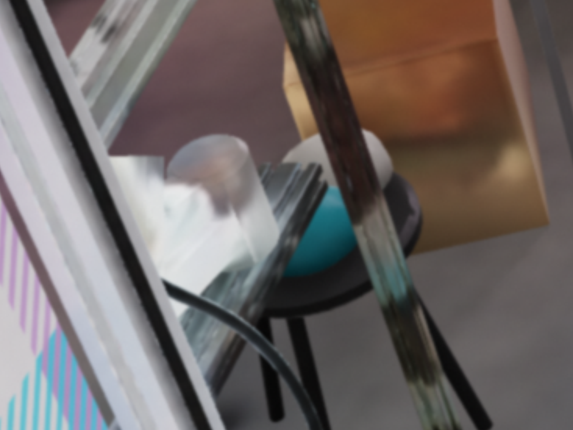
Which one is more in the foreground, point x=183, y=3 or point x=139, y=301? Point x=139, y=301.
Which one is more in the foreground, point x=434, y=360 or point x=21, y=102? Point x=21, y=102.
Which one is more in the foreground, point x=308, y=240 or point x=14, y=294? Point x=14, y=294.
